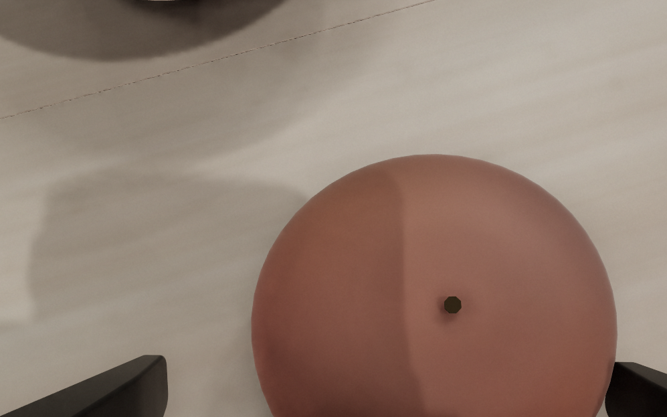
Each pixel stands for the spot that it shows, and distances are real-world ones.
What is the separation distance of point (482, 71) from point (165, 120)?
3.98 inches

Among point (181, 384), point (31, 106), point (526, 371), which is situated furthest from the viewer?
point (31, 106)

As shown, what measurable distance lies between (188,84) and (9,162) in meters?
0.06

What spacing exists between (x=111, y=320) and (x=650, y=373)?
0.13 metres

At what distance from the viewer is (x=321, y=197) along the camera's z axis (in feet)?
0.34

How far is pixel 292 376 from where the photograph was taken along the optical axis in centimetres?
9.0

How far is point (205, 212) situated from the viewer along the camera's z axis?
0.16m

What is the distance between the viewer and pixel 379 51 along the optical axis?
0.570 ft

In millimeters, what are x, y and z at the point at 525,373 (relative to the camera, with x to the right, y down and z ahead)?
(30, 25, 83)

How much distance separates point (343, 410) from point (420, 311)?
0.065ft

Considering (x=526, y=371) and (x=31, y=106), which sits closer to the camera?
(x=526, y=371)

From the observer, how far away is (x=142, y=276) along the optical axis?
0.15 m

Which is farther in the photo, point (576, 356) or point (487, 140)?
point (487, 140)

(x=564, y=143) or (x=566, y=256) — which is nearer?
(x=566, y=256)

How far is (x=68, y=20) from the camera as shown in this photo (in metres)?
0.18

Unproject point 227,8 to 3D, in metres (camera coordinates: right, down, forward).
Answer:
(-0.035, -0.067, 0.178)

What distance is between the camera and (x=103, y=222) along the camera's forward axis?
0.16 m

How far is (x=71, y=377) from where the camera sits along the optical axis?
0.477 feet

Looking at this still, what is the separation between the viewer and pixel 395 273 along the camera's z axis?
0.288 ft

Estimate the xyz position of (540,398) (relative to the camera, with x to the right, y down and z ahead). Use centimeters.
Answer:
(3.2, 2.9, 8.2)

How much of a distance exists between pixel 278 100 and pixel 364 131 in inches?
1.14

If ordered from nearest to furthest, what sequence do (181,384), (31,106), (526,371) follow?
1. (526,371)
2. (181,384)
3. (31,106)
